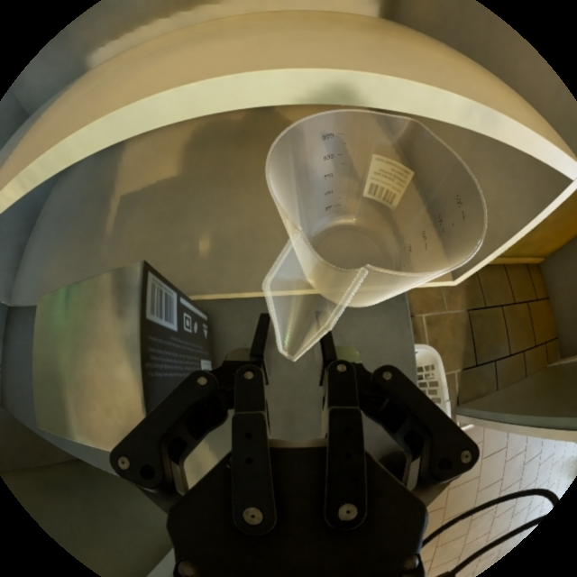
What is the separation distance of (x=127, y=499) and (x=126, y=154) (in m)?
0.662

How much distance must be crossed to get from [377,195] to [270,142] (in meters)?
0.191

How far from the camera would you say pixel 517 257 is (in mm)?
1020

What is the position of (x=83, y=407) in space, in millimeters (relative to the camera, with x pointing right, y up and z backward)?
(-118, -69, -88)

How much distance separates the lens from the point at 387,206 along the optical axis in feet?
0.657

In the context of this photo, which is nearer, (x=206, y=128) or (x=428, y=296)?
(x=206, y=128)

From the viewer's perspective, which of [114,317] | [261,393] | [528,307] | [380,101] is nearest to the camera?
[380,101]

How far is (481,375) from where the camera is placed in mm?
888

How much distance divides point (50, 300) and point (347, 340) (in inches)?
10.03

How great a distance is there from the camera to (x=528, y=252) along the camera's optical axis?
954 millimetres

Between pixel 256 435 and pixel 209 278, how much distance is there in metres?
0.185

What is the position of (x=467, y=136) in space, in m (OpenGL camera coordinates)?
(0.172, 0.146, -0.148)

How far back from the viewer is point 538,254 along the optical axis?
3.178 ft

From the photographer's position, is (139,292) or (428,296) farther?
(428,296)

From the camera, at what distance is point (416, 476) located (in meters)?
0.058

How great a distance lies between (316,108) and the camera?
0.332 metres

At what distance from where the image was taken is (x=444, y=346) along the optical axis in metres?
0.964
